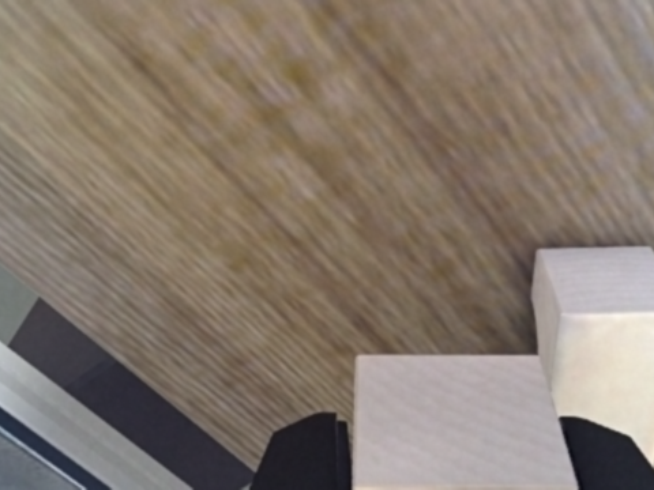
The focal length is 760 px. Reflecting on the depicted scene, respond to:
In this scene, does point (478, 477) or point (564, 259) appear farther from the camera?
point (564, 259)

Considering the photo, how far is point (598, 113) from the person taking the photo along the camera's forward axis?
17.7 centimetres

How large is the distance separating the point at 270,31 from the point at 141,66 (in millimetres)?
31

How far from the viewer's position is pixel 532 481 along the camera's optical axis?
0.101 metres

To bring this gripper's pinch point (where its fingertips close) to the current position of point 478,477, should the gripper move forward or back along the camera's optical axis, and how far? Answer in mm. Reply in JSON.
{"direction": "back", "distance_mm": 23}

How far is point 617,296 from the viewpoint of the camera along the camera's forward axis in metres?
0.176

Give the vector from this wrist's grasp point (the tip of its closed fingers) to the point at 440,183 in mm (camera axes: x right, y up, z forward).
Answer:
(9, 52, 64)

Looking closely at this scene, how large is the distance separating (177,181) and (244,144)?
20mm

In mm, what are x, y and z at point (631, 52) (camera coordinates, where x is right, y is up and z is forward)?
(69, 44, 169)

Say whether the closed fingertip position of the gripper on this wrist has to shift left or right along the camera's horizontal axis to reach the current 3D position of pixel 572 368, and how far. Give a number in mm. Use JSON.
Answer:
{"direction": "right", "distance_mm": 39}

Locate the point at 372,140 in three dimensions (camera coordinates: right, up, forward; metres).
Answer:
(0.011, 0.025, 0.184)

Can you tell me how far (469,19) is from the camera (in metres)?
0.167

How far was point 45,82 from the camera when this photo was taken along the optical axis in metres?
0.180

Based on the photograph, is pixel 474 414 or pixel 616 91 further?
pixel 616 91

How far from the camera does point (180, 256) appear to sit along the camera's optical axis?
0.203m

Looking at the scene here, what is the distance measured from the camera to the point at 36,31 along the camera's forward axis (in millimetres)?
174

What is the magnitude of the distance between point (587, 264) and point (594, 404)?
0.035 metres

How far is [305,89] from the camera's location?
0.583 feet

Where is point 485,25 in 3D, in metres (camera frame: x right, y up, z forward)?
(0.035, 0.049, 0.168)

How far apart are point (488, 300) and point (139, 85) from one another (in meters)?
0.106

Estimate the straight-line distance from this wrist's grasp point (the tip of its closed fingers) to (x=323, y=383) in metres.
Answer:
0.102

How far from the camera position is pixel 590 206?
19.0 cm

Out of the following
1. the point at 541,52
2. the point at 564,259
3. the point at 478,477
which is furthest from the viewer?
the point at 564,259

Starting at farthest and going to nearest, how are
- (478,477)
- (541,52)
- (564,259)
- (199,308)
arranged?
(199,308) → (564,259) → (541,52) → (478,477)

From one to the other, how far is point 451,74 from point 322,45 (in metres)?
0.030

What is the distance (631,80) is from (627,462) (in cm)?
9.9

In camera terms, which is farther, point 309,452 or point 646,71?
point 646,71
